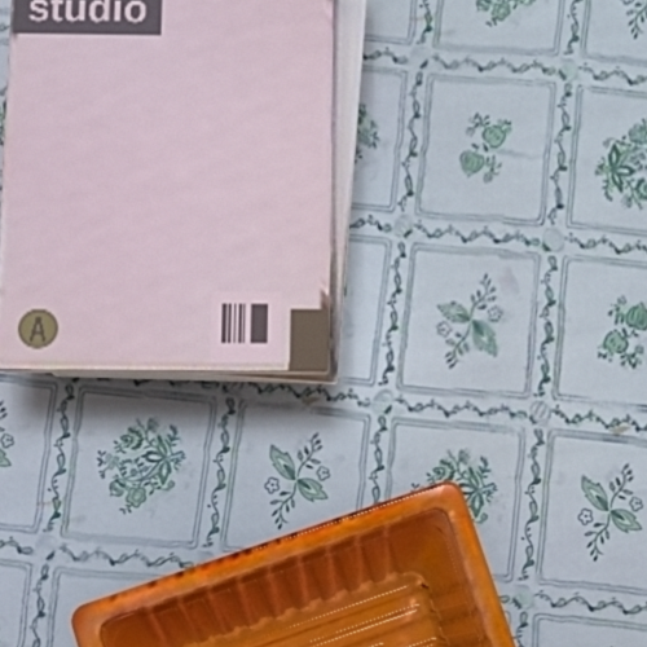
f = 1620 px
From the pink book seen at column 114, row 27 to pixel column 197, row 370 it is 0.183 m.
From pixel column 16, row 312 to pixel column 67, row 180 it is 0.071 m.
From pixel column 303, row 617 to pixel column 157, row 233 it is 0.228 m.
From pixel column 157, row 351 to pixel column 505, row 643 it is 0.229 m.
The pink book seen at column 114, row 27 sits 0.837 m from the camera.
Pixel column 67, row 180 lies at roughly 0.825 m from the camera.
